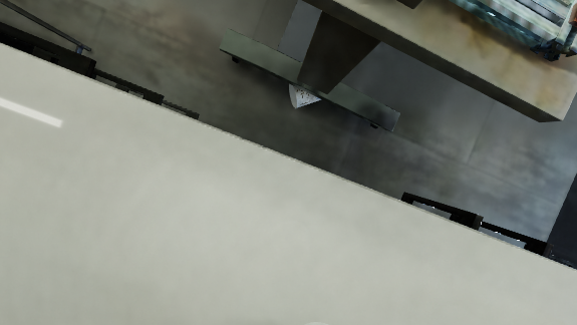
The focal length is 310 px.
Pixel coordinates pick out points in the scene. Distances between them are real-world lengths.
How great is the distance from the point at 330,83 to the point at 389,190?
50.2 cm

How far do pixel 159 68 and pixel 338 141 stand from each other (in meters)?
0.657

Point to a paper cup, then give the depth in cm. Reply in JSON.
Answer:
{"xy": [298, 100], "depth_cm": 103.5}

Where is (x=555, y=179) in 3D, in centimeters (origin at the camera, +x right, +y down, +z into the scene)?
(108.1, 6.8, 118.2)

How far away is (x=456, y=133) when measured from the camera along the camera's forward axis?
3.775ft

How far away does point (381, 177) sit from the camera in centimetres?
114.0

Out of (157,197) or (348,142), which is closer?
(157,197)

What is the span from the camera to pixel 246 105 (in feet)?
3.618

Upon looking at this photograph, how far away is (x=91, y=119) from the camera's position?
0.792 feet

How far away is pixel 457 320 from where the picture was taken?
0.265 meters

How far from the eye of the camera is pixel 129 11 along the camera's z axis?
1071 mm

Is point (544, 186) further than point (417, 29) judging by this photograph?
Yes

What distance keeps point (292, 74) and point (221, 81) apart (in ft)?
0.863

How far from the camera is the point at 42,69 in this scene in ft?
0.783

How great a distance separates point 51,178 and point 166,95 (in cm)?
90.7

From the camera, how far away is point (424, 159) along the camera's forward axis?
3.764ft

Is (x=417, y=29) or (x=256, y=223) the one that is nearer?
(x=256, y=223)

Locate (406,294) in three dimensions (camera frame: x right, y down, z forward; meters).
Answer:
(0.105, 0.117, 0.261)
